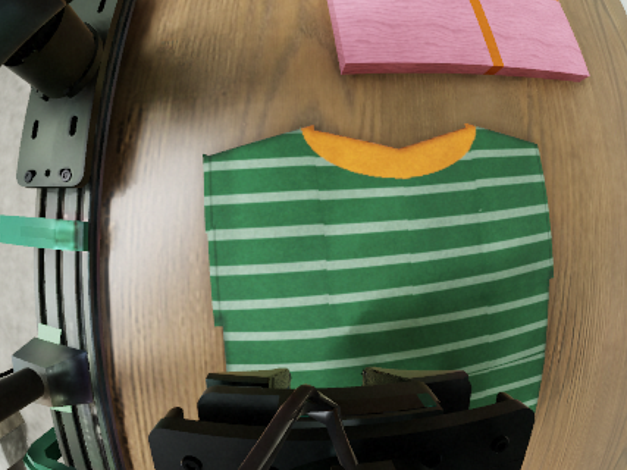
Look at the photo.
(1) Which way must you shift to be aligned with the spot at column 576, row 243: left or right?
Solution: From what I can see, right.
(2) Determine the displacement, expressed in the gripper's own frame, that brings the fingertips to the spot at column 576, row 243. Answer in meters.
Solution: It's 0.272 meters right, 0.057 meters up and 0.112 meters forward.
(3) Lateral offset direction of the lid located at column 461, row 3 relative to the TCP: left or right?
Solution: Right, judging by the image.
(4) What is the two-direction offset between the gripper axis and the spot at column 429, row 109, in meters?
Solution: The in-plane displacement from the gripper axis to the spot at column 429, row 109 amounts to 0.098 meters right and 0.183 meters up.
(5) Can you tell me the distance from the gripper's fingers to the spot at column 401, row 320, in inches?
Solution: 4.2 inches.
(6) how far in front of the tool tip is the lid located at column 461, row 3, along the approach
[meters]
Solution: 0.090 meters more.
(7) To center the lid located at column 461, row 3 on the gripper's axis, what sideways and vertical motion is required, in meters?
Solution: You'd move 0.145 meters right and 0.298 meters up.
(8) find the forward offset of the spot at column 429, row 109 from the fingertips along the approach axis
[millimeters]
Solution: 102 millimeters from the fingertips.
